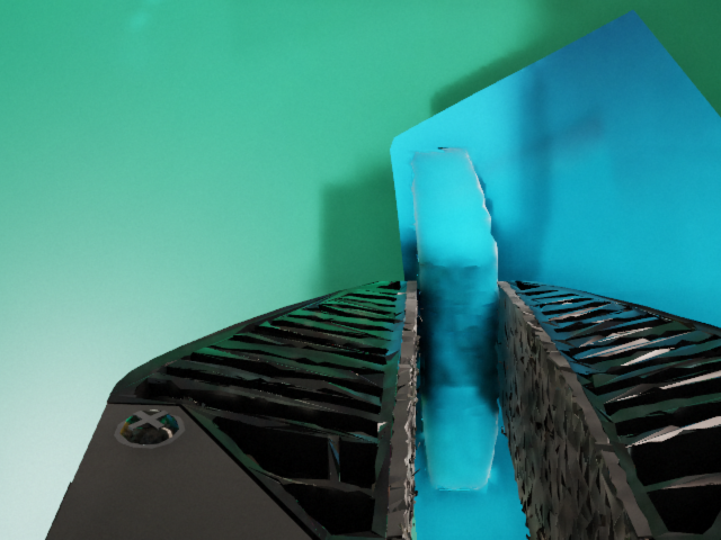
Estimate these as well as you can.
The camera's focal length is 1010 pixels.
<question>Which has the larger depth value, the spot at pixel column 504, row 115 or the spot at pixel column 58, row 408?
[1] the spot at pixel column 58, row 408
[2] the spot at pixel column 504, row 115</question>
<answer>1</answer>
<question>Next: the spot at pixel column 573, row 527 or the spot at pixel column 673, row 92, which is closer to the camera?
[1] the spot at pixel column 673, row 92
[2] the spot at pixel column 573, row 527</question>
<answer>2</answer>
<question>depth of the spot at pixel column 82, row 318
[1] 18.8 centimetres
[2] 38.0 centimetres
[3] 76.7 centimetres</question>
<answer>1</answer>
